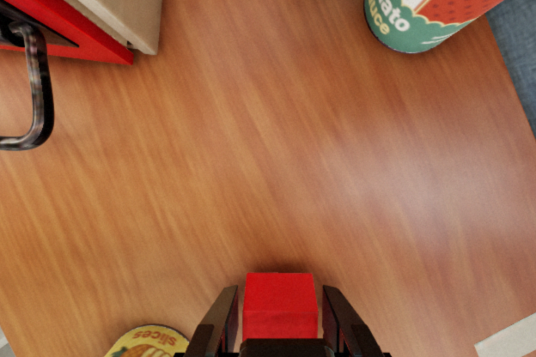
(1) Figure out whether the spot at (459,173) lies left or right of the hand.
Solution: Right
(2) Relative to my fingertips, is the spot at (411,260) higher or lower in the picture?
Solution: Higher
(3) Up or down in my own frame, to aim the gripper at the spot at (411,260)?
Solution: Up
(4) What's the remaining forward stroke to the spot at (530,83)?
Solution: 0.3 in
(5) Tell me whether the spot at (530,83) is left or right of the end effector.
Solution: Right
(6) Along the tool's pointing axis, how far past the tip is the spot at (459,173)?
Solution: 0.6 in
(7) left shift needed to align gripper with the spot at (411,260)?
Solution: No
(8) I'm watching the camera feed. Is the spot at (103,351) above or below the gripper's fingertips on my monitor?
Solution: Below
